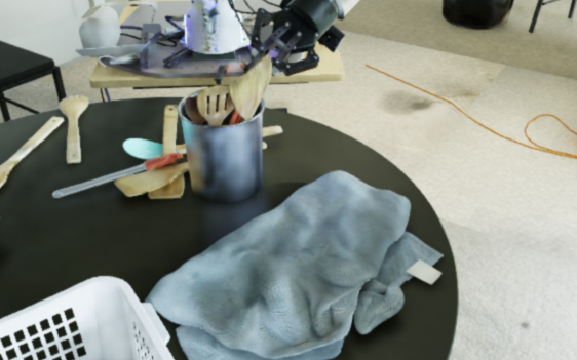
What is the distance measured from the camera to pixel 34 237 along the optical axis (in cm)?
97.4

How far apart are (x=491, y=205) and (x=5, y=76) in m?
1.87

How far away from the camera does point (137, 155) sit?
3.739ft

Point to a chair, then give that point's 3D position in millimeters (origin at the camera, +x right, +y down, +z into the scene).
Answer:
(11, 68), at (-1028, -416, 2283)

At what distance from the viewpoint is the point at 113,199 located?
1.06 metres

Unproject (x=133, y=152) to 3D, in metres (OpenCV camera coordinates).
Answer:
(-0.291, -0.052, 1.149)

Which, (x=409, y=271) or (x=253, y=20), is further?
(x=253, y=20)

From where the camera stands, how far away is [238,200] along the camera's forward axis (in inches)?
41.18

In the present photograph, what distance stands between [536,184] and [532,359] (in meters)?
0.95

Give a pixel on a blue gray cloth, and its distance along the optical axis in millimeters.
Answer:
(231, 289), 861 millimeters

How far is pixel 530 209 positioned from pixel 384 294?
1.67 meters

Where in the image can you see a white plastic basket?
(114, 350)

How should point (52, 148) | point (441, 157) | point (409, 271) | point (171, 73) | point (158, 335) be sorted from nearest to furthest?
1. point (158, 335)
2. point (409, 271)
3. point (52, 148)
4. point (171, 73)
5. point (441, 157)

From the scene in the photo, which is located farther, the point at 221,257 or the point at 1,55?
the point at 1,55

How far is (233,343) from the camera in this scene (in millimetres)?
766

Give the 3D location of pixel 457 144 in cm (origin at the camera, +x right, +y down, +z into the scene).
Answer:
(76.0, -16.2, 271.6)

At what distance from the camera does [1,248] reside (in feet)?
3.12

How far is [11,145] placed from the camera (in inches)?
48.03

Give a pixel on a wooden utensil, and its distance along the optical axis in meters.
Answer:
(127, 186), 1.063 meters

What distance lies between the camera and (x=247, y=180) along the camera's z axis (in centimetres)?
103.3

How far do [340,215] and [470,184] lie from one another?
63.44 inches
